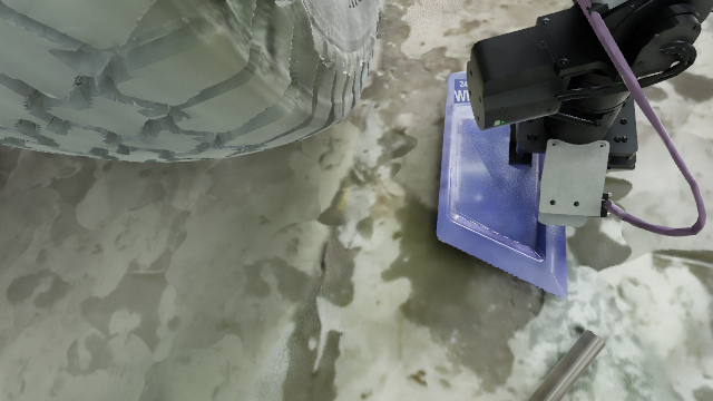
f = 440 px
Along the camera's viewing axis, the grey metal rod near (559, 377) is 41.9 cm out.
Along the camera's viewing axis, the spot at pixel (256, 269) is 55.0 cm out.
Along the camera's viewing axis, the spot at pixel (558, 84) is 32.0 cm out.
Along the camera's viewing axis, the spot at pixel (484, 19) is 62.3 cm out.
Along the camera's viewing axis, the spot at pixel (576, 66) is 29.7 cm out.
